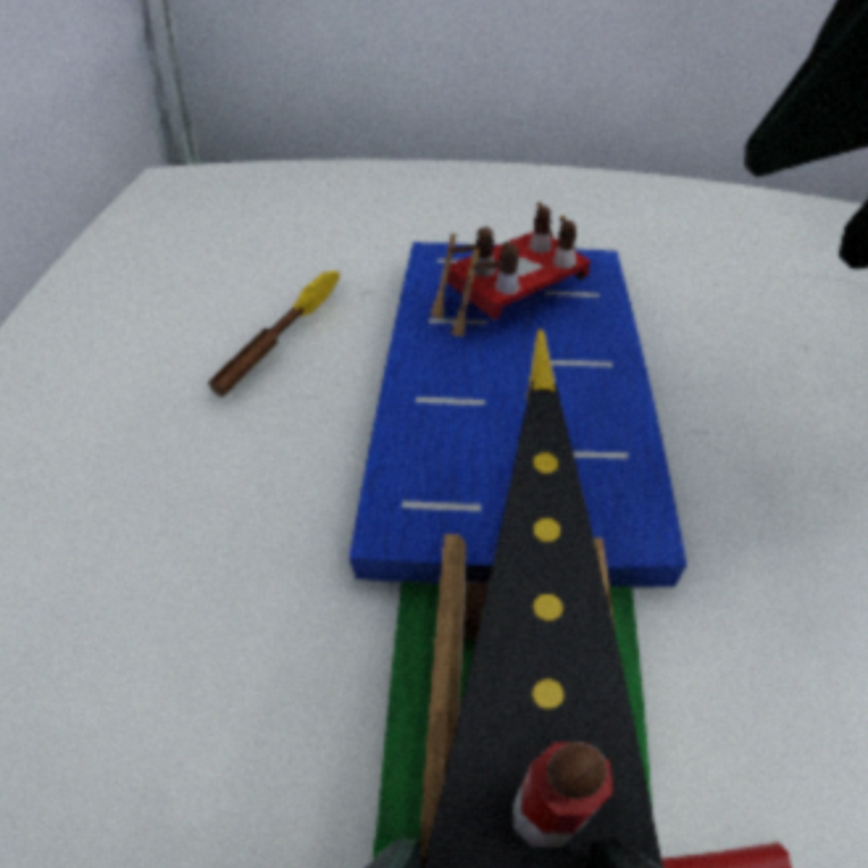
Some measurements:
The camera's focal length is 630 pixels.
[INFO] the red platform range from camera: 304 millimetres
